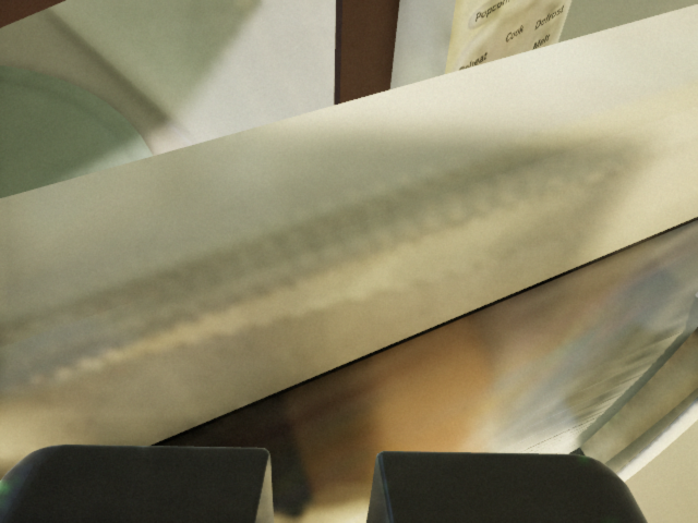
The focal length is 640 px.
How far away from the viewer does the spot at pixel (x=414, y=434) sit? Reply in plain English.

The distance between the lens and the spot at pixel (x=414, y=434) is 0.140 meters.

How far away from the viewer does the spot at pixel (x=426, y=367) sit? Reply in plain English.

The distance between the lens and the spot at pixel (x=426, y=367) is 0.116 meters.

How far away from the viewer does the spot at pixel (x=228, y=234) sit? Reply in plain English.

The distance between the lens and the spot at pixel (x=228, y=234) is 0.073 meters.

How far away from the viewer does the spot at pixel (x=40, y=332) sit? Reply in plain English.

The distance between the lens and the spot at pixel (x=40, y=332) is 0.067 meters.

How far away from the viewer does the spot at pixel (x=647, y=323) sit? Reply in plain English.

The distance between the lens and the spot at pixel (x=647, y=323) is 0.157 meters.

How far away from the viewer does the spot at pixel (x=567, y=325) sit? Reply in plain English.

The distance between the lens and the spot at pixel (x=567, y=325) is 0.133 meters.

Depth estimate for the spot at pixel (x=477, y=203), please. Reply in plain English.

The estimated depth of the spot at pixel (x=477, y=203) from the camera is 0.082 meters.

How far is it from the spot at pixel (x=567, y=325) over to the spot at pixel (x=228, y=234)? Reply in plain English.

A string stretched from the spot at pixel (x=567, y=325) to the spot at pixel (x=228, y=234) would measure 0.086 meters.

